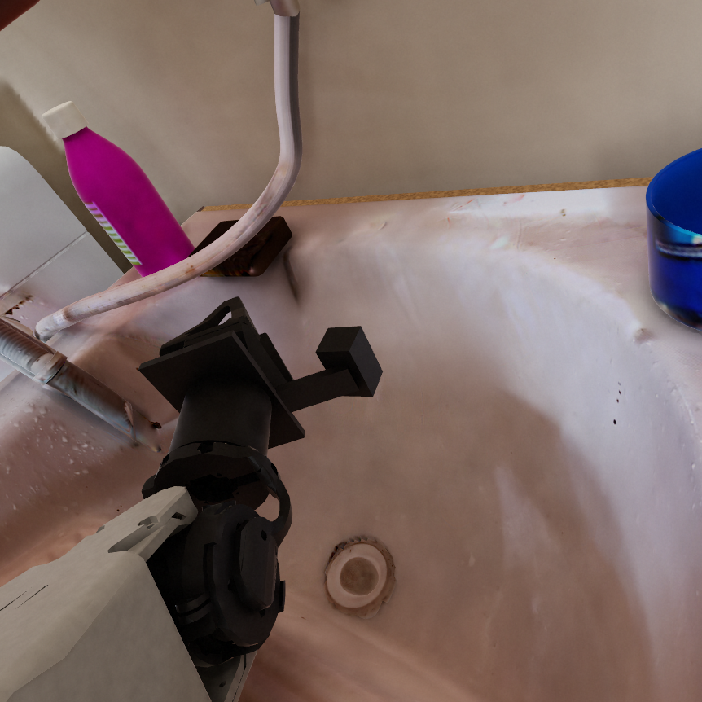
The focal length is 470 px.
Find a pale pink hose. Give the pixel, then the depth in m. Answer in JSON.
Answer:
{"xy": [282, 97], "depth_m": 0.365}

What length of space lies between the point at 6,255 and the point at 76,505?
31.4 cm

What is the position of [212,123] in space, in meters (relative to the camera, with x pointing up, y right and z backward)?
(0.248, -0.150, -0.525)

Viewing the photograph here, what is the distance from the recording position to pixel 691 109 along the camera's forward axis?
0.300 m

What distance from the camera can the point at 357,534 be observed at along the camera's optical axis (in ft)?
1.600

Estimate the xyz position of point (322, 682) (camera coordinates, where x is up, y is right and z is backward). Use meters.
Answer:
(-0.201, -0.017, -0.282)

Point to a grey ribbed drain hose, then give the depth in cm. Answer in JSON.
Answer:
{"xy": [36, 361], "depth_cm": 43.3}

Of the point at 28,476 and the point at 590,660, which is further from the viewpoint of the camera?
the point at 28,476

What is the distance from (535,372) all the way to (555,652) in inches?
7.81

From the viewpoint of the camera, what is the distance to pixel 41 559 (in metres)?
0.427

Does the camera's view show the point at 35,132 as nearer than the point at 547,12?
No

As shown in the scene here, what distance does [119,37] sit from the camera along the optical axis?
0.503 m

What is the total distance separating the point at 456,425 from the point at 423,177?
9.40 inches

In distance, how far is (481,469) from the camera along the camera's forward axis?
433mm

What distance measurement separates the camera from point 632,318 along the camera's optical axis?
0.264 m

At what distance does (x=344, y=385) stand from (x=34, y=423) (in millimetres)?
335

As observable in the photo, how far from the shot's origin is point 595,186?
358mm

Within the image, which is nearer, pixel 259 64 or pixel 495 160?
pixel 495 160

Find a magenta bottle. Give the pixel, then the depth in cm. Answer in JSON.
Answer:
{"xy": [94, 181], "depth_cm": 43.6}

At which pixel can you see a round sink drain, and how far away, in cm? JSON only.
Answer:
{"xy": [358, 583], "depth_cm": 47.5}

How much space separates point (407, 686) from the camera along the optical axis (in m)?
0.309
